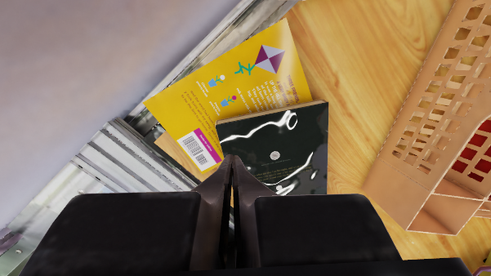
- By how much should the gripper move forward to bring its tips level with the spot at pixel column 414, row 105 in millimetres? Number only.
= 104
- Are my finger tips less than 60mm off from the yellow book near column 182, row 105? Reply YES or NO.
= NO.
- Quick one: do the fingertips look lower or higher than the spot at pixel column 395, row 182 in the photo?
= Higher.
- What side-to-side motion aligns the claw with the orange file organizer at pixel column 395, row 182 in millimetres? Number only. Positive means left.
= -229
